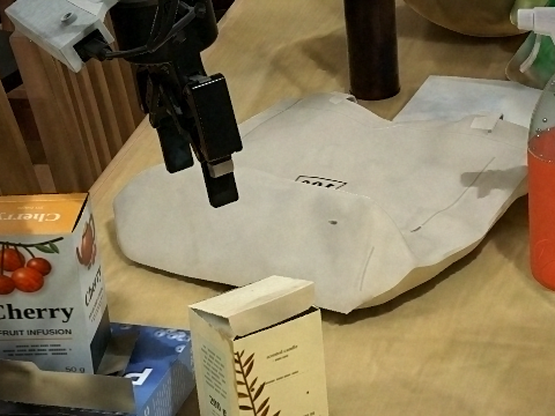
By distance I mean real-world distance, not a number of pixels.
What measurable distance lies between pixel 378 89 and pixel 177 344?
0.59 m

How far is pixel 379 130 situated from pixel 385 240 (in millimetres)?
247

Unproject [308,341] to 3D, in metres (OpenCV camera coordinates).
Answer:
(0.024, 0.103, 1.582)

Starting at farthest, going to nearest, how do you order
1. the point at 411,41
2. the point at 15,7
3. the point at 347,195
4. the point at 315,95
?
the point at 411,41, the point at 315,95, the point at 347,195, the point at 15,7

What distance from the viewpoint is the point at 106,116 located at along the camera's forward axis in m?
2.46

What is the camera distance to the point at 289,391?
159.0 cm

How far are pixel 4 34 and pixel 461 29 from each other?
0.52 m

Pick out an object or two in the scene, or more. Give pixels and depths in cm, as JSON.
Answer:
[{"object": "dark brown cylindrical container", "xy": [375, 83], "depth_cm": 218.2}, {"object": "white box", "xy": [30, 304], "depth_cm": 160.8}]

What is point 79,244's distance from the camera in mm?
1591

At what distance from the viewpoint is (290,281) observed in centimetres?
159.4

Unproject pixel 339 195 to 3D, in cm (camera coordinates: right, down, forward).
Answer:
(5.4, -1.1, 180.9)

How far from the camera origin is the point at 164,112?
1576 mm

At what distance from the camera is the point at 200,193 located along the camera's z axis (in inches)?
74.59

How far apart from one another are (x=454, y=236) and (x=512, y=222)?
0.352 feet

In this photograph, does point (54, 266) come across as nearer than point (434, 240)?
Yes

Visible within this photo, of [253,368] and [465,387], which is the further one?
[465,387]

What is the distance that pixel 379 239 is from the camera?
1.77 metres

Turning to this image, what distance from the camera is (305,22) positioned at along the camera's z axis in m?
2.41
